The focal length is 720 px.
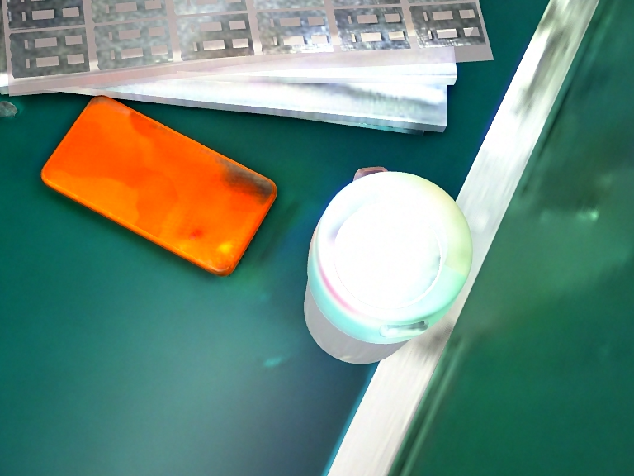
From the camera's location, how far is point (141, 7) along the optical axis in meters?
0.556

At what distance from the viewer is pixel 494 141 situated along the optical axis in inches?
23.65

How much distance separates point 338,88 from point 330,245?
0.239 m

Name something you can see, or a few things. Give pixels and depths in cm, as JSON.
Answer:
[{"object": "water bottle", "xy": [371, 291], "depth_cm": 36.7}, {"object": "orange phone", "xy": [113, 166], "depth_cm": 55.9}]

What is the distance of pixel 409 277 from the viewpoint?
370mm

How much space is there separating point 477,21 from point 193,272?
303mm

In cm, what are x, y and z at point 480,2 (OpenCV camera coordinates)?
(14.7, -21.1, 64.1)

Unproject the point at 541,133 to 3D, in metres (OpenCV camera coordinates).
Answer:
(0.191, -0.089, 0.608)

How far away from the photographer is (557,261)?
1.884 feet

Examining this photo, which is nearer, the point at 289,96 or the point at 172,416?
the point at 172,416

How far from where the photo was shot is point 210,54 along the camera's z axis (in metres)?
0.550

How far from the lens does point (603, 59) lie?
0.634 meters

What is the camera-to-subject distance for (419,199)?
388mm

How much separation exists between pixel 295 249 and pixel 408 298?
0.206 m

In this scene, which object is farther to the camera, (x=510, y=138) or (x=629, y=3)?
(x=629, y=3)

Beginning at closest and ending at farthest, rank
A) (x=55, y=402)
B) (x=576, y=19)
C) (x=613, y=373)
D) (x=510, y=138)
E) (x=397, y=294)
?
(x=397, y=294), (x=55, y=402), (x=613, y=373), (x=510, y=138), (x=576, y=19)

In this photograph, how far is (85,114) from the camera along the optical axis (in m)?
0.571

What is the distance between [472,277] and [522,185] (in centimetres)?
9.3
